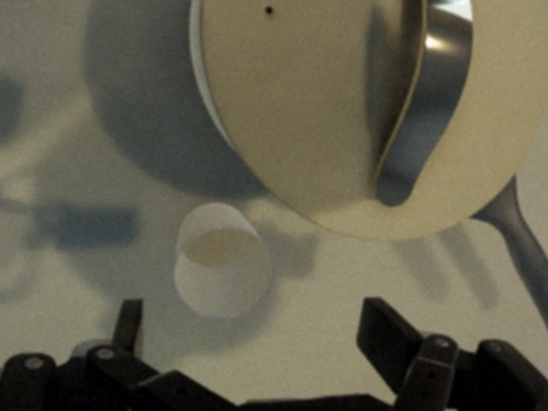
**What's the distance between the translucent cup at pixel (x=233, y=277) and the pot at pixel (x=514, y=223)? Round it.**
They're about 21 cm apart.

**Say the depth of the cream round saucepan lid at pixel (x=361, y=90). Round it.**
Roughly 19 cm from the viewpoint.

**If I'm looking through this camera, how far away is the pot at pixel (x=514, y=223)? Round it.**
Estimated at 26 cm.

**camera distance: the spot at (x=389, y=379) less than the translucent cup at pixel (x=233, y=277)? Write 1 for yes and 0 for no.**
1

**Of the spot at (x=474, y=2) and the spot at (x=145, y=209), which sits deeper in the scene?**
The spot at (x=145, y=209) is farther.

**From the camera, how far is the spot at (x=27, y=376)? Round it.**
The camera is 9 cm from the spot at (x=27, y=376).

